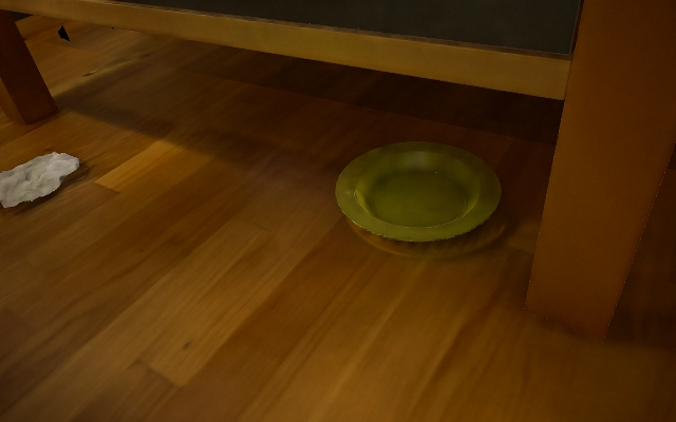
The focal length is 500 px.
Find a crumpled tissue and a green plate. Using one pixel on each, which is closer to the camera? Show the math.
Crumpled tissue: at (30, 176), depth ≈ 66.6 cm
Green plate: at (429, 175), depth ≈ 59.7 cm
Depths: 59.7 < 66.6
Answer: green plate
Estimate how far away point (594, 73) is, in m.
0.29
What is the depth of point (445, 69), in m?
0.34
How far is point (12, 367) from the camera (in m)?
0.44
